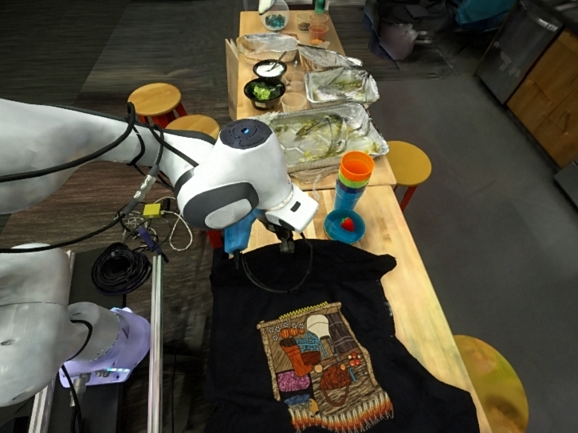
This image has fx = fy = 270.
How far is the spot at pixel (223, 302) from where the picture was taken?
[A] 71.2 centimetres [B] 323.7 centimetres [C] 33.4 centimetres [D] 151.8 centimetres
-> [A]
What's the range from the camera to the foil tray at (316, 55)?
[A] 77.4 centimetres [B] 127.8 centimetres [C] 28.3 centimetres [D] 46.8 centimetres
-> [B]
Checking: how far is the bowl at (337, 233) from my camera right now?
[A] 134.3 centimetres [B] 82.9 centimetres [C] 51.2 centimetres [D] 217.7 centimetres
-> [B]
closer to camera: the spot at pixel (241, 73) or the spot at pixel (200, 325)?
[A] the spot at pixel (241, 73) [B] the spot at pixel (200, 325)
-> [A]
